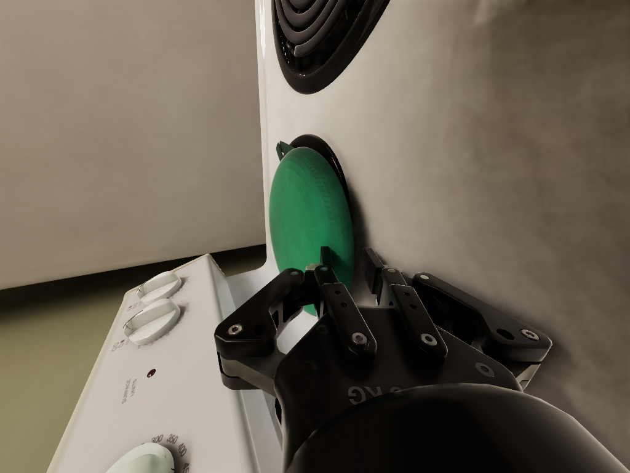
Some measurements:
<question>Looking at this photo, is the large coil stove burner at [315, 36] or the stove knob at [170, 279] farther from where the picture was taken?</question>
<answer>The stove knob</answer>
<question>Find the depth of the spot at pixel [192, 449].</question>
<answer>Approximately 12.9 cm</answer>
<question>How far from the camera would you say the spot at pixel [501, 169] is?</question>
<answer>Approximately 9.1 cm</answer>
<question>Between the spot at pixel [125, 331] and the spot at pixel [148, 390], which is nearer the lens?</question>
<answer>The spot at pixel [148, 390]</answer>
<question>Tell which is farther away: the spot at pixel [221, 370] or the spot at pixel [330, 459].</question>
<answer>The spot at pixel [221, 370]</answer>
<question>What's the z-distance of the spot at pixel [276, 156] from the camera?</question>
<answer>Approximately 31.7 cm</answer>
